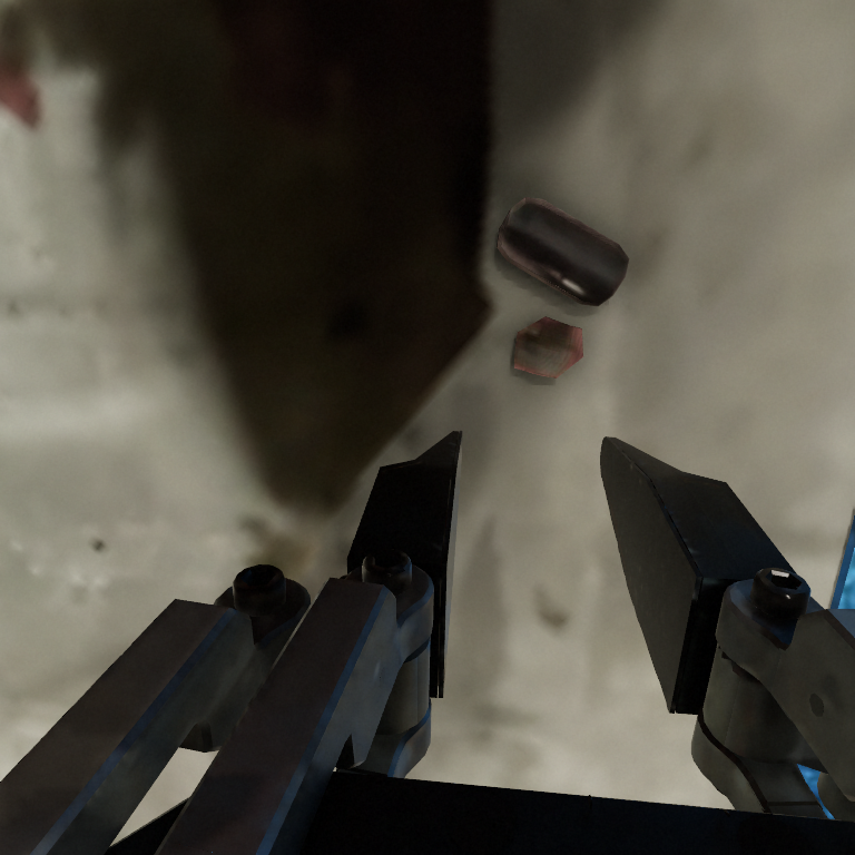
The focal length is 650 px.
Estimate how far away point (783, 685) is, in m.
0.061
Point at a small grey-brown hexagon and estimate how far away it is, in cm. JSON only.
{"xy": [544, 356], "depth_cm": 21.0}
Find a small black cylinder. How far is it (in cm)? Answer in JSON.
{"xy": [558, 257], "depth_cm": 19.5}
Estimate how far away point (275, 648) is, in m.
0.063
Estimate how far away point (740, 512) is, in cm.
8.8
